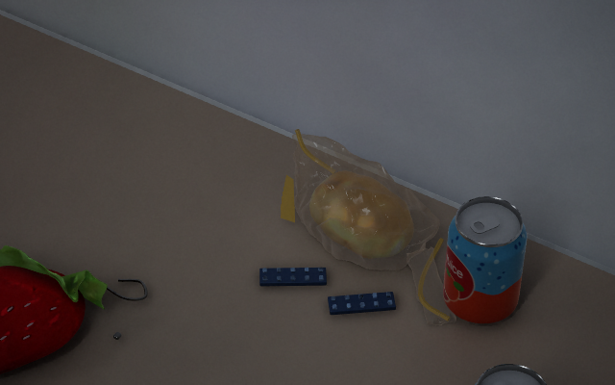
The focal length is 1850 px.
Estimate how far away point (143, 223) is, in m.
1.55
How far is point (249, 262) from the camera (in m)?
1.52
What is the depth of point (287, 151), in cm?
161.5
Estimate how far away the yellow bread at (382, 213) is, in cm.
150.8
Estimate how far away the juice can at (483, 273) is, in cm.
148.6
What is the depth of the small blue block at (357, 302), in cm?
151.4
